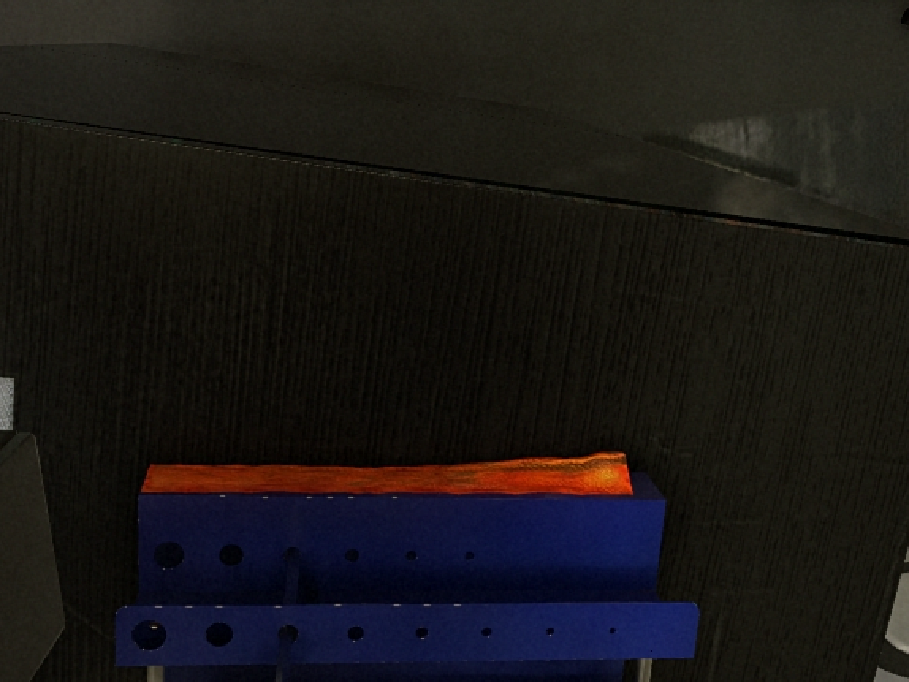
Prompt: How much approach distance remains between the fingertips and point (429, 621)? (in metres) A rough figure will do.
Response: 0.21 m.

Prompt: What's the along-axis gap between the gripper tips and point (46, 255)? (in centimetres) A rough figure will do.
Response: 28 cm.

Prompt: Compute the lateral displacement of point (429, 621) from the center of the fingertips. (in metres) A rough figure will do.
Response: Left by 0.02 m.

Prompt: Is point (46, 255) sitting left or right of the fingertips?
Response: Left.

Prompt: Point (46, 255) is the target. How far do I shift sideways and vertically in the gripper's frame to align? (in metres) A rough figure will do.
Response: Left by 0.16 m; down by 0.04 m.

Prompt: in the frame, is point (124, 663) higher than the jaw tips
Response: No.

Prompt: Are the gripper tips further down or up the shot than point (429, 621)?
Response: Up.

